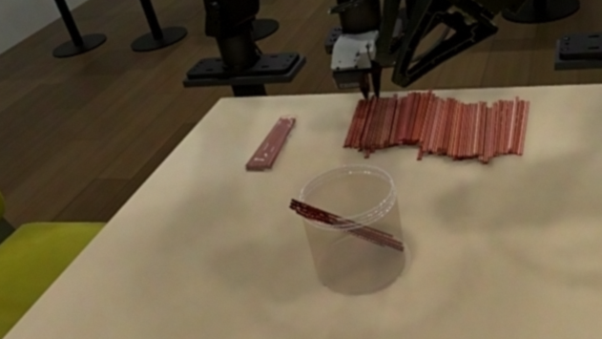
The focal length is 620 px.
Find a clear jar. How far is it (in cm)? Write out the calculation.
Pixel: (370, 262)
Edge pixels: (340, 166), (368, 291)
Size in the image = √((368 − 340)² + (291 − 166)²) = 128 px
Real size ≈ 12.5 cm
Depth = focal length × real size ÷ size in the image = 620 × 12.5 ÷ 128 = 60.5 cm
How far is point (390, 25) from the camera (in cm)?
49.2
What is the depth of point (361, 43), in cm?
76.9
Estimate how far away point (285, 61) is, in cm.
104.9
